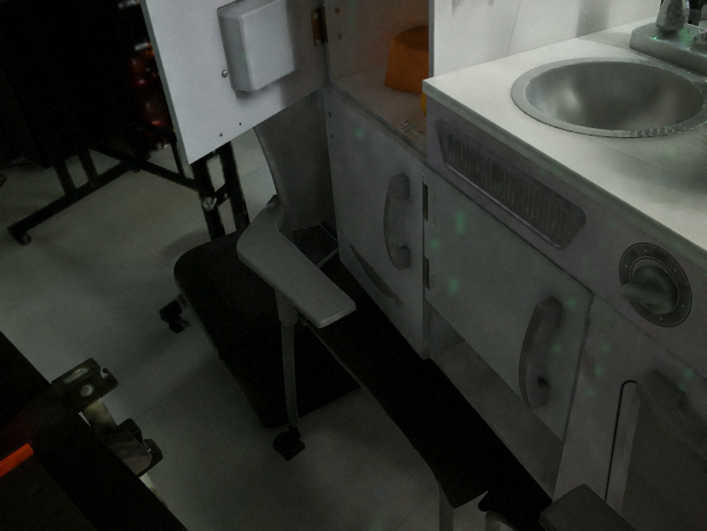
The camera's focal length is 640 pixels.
What's the camera's distance to the spot at pixel x=428, y=507 (mm)? -> About 1216 mm
From the camera's viewpoint, is the tap knob seen at x=678, y=17 closer in than the oven knob seen at x=645, y=286? -> No
Straight-line distance, the tap knob seen at x=678, y=17 to the cabinet door seen at x=365, y=194 (mm)? -> About 394 mm
